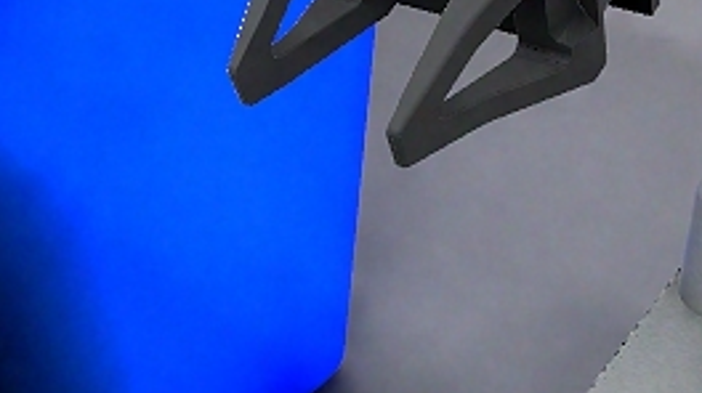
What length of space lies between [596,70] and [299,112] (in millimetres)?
628

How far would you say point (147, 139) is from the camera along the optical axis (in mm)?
839

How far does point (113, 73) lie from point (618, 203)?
86.9cm

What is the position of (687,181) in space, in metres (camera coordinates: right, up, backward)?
(0.460, 0.020, -1.516)

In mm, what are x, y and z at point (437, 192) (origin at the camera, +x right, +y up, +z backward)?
(117, 6, -1503)

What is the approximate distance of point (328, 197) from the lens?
1.019 m

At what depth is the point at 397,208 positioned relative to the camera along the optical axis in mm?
1473

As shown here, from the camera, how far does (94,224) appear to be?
0.846 metres

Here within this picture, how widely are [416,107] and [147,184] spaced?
61.2cm

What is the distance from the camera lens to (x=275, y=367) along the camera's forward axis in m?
1.094

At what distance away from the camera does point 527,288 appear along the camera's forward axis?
1330 millimetres

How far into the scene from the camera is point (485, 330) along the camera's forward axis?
126.8 centimetres

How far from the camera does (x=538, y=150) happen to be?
5.215ft

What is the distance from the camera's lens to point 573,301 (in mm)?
1308

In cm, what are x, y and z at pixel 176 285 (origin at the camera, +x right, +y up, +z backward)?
(-14.5, -7.4, -94.1)
